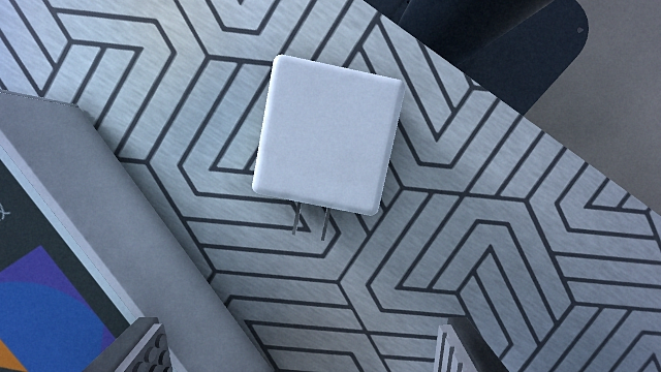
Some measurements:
What direction, left or right, puts the gripper in line with the point at (70, 22)?
Left
Tell me if the tool tip is pointed at the white charger with no more than 3 centimetres of miss.
No
how far in front of the tool tip is the white charger, along the approach
Approximately 4 centimetres
How far does the point at (402, 90) sit from the gripper fingertips?
Approximately 9 centimetres
What left-right shift would put the TCP in line with the point at (286, 125)?
Left 1 centimetre
